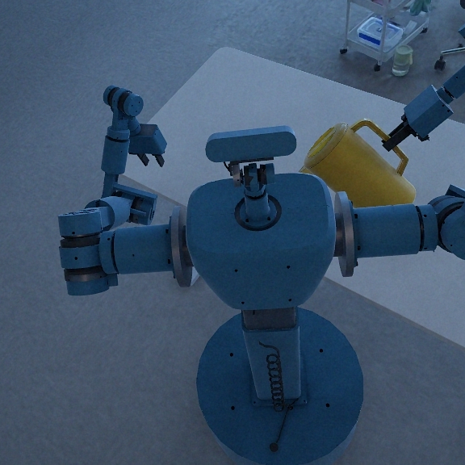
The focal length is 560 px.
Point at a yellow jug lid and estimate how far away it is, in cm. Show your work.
Position in the image: (336, 135)
Opposite edges: (303, 166), (346, 123)
Size in the image = sqrt((346 - 303)^2 + (166 - 123)^2) = 61 px
Physical size: about 14.6 cm
Depth = focal length * physical size / size in the image = 560 * 14.6 / 61 = 134.0 cm
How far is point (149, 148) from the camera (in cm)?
164.0
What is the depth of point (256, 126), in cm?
190.8
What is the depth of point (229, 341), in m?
1.99
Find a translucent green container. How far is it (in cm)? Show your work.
Position in the image: (400, 64)
Opposite edges: (401, 75), (403, 44)
Size in the image = sqrt((403 - 401)^2 + (75 - 44)^2) = 31 px
Physical size: about 15.8 cm
Depth = focal length * physical size / size in the image = 560 * 15.8 / 31 = 285.4 cm
